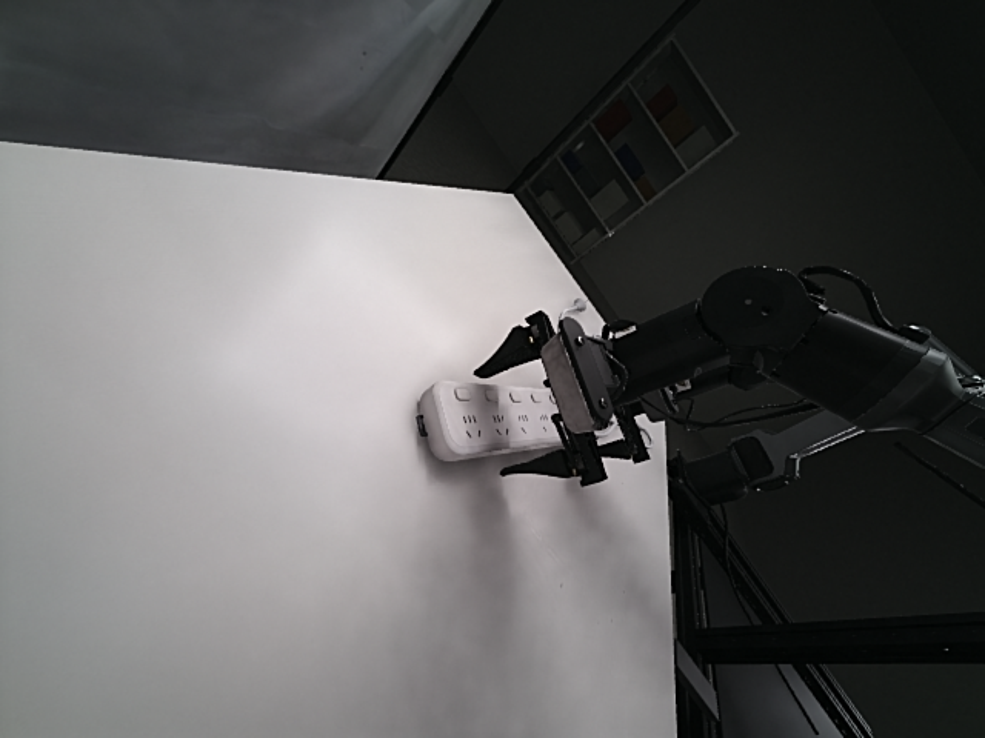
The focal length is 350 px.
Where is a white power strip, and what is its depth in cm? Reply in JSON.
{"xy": [465, 411], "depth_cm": 32.2}
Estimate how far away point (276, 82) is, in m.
0.59
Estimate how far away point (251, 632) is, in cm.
17.2
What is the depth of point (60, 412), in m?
0.16
